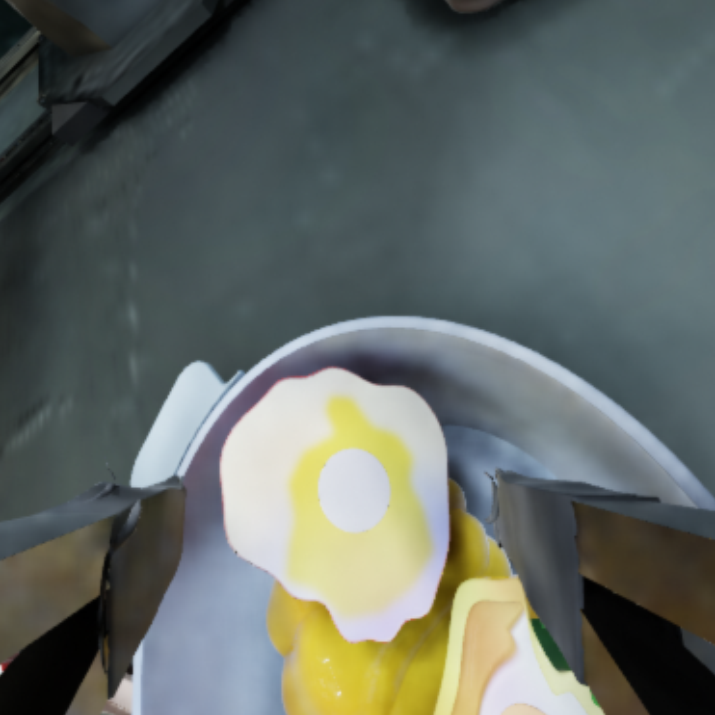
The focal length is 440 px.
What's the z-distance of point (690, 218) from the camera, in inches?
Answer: 4.9in
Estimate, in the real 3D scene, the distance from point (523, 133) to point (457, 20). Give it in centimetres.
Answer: 7.1cm
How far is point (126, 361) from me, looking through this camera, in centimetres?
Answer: 21.5cm
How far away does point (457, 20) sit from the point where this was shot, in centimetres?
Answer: 16.2cm
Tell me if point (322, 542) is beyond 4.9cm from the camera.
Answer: yes
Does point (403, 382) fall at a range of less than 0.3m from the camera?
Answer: yes
